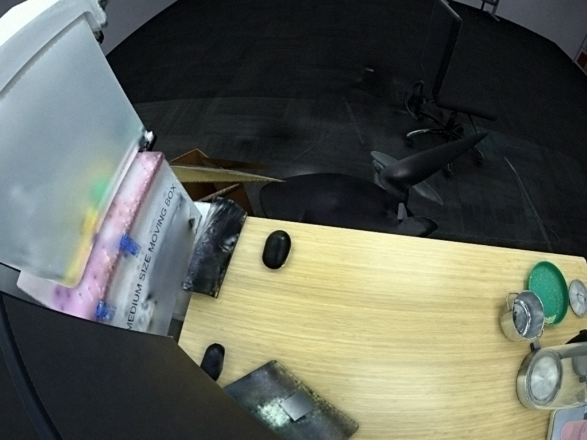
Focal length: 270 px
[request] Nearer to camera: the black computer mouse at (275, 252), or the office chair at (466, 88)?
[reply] It looks like the black computer mouse is nearer.
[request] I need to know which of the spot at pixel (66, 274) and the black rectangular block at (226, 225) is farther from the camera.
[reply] The black rectangular block at (226, 225).
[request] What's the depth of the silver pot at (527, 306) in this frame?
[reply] About 49.5 cm.
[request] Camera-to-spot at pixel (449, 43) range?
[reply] 103.4 cm or so.
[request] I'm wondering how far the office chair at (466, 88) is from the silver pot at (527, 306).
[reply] Approximately 154.0 cm.
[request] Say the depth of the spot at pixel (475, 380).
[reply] 44.2 cm or so.
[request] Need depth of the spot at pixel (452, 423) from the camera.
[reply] The spot at pixel (452, 423) sits about 40.2 cm away.
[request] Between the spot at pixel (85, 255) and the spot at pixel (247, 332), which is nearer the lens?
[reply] That's the spot at pixel (85, 255).
